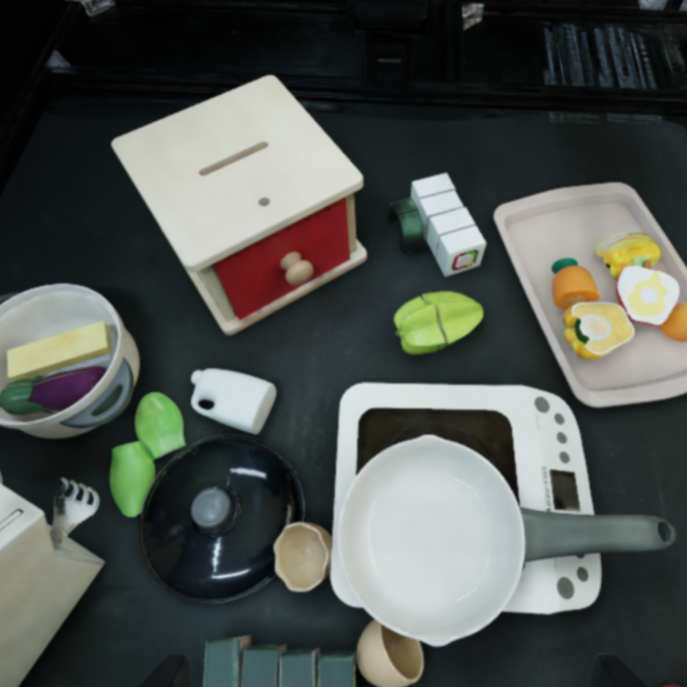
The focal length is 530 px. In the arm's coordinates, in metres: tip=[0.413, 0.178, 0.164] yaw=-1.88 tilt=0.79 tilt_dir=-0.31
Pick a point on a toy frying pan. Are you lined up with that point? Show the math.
Toy frying pan: pixel (431, 556)
Going straight down, the gripper lands at: (381, 632)
Offset right in the image ≈ 0.033 m
Offset up in the image ≈ 0.042 m
Image right, in the arm's axes = (cos(yaw), sin(yaw)) = (cos(-1.88), sin(-1.88)) = (-0.304, -0.953)
Image up, in the arm's axes = (-sin(yaw), cos(yaw)) = (0.953, -0.304)
Move = offset right × image right + offset up × image up = 0.033 × (-0.304, -0.953) + 0.042 × (0.953, -0.304) = (0.030, -0.044) m
New position = tip + move = (0.413, 0.178) + (0.030, -0.044) = (0.443, 0.134) m
Length of the move = √(0.030² + (-0.044)²) = 0.053 m
Lined up (within 0.02 m)? 0.053 ≥ 0.02, so no
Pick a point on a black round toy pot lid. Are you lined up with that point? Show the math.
Black round toy pot lid: pixel (189, 546)
Going straight down, the gripper lands at: (381, 632)
Offset right in the image ≈ -0.133 m
Offset up in the image ≈ 0.052 m
Image right, in the arm's axes = (cos(yaw), sin(yaw)) = (cos(-1.88), sin(-1.88)) = (-0.304, -0.953)
Image up, in the arm's axes = (-sin(yaw), cos(yaw)) = (0.953, -0.304)
Move = offset right × image right + offset up × image up = -0.133 × (-0.304, -0.953) + 0.052 × (0.953, -0.304) = (0.090, 0.111) m
New position = tip + move = (0.413, 0.178) + (0.090, 0.111) = (0.503, 0.289) m
Length of the move = √(0.090² + 0.111²) = 0.143 m
Lined up (within 0.02 m)? 0.143 ≥ 0.02, so no
